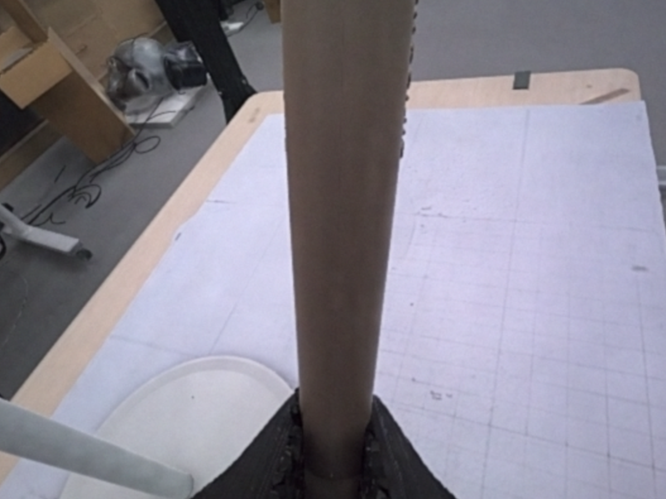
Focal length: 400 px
If I'm looking through this camera, how far away is the spot at <191, 228>?
Answer: Somewhere near 507 millimeters.
Does the spot at <501, 440> lie farther from the camera than the spot at <5, 447>? True or false?
Answer: True.
So which is further, the spot at <135, 274> or the spot at <177, 403>?
Answer: That's the spot at <135, 274>.
Which is farther away in this picture, the spot at <139, 279> or the spot at <201, 326>?
Answer: Looks like the spot at <139, 279>.
I'm wondering how far the spot at <201, 326> is from the spot at <139, 279>.
Answer: Approximately 153 millimeters.
